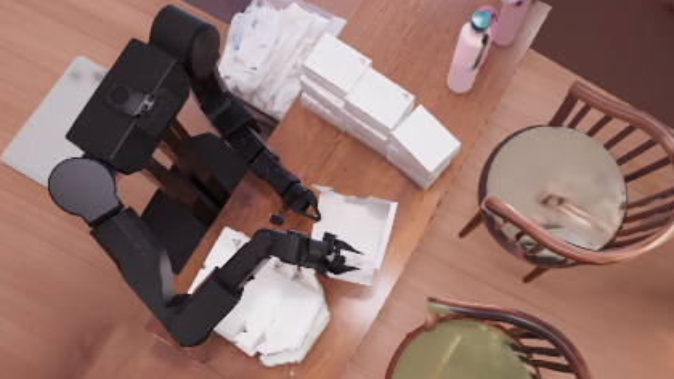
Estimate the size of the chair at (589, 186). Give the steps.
Real size ≈ 85.3 cm
Opposite edges: (523, 280), (643, 110)
Size in the image = √((643 − 523)² + (280 − 110)²) = 208 px
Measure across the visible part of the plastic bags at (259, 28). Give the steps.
Real size ≈ 16.0 cm
Opposite edges: (234, 23), (275, 32)
Size in the image = √((275 − 234)² + (32 − 23)²) = 42 px
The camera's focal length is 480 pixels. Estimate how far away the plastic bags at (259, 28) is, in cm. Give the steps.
Distance from the camera = focal length × real size / size in the image = 480 × 16.0 / 42 = 182.9 cm
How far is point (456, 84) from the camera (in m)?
1.545
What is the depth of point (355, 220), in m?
1.273
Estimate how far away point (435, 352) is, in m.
1.649
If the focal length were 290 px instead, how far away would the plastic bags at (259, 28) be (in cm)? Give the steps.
Distance from the camera = focal length × real size / size in the image = 290 × 16.0 / 42 = 110.5 cm
